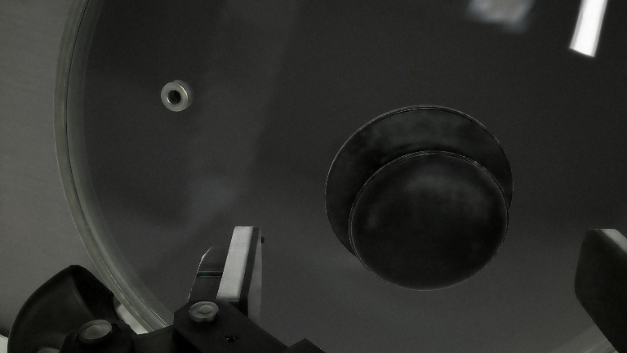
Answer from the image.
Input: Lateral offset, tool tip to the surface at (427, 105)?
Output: 0.2 inches to the right
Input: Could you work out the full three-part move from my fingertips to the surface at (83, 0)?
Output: 3.9 inches to the left; 2.4 inches up; 1.5 inches forward
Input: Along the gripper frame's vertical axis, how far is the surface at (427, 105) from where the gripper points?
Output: 1.3 inches up
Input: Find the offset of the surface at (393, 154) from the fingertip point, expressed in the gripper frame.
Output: 0.2 inches to the left; 0.8 inches up; 0.6 inches forward
